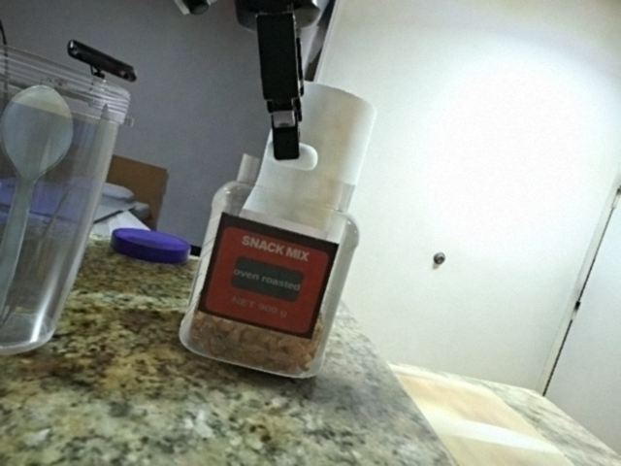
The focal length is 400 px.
**Question:** How far into the scene is the clear jar at 259,216, counting from the camera? Use centimeters. No need to be exact. Tell me briefly.
**Answer:** It's about 31 cm away.

**Question:** In this picture, how far from the camera is pixel 263,19? Use centimeters. No need to be exact. Tell me briefly.
**Answer:** Roughly 29 cm from the viewpoint.

**Question:** How far is pixel 301,238 from me, looking through this camera? Use centimeters. No need to be exact. Tell me briefly.
**Answer:** Estimated at 32 cm.

**Question:** What is the distance between the camera and pixel 441,418? Use centimeters. No need to be exact. Tell me briefly.
**Answer:** Roughly 53 cm.

